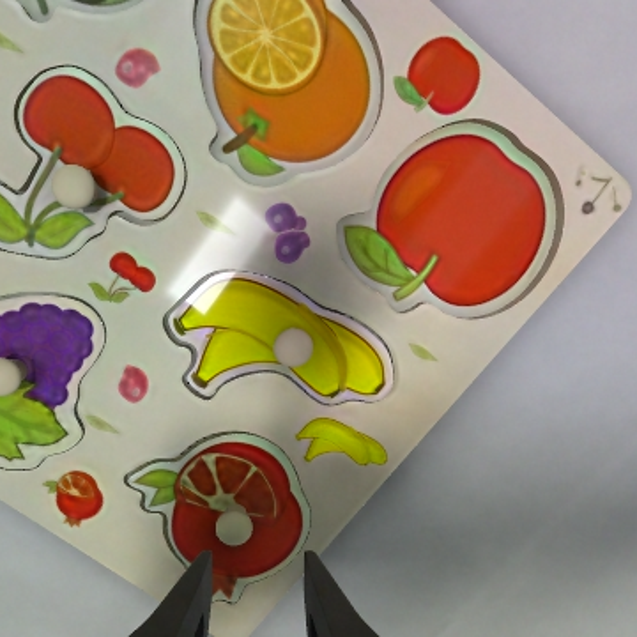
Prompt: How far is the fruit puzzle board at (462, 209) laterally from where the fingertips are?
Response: Right: 6.9 cm

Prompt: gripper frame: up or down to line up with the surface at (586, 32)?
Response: Up

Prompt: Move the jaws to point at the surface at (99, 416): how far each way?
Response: Left: 5.7 cm and up: 3.6 cm

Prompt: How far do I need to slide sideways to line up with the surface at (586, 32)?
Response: Right: 10.6 cm

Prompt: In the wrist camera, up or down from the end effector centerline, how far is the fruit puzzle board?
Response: Up: 10.8 cm

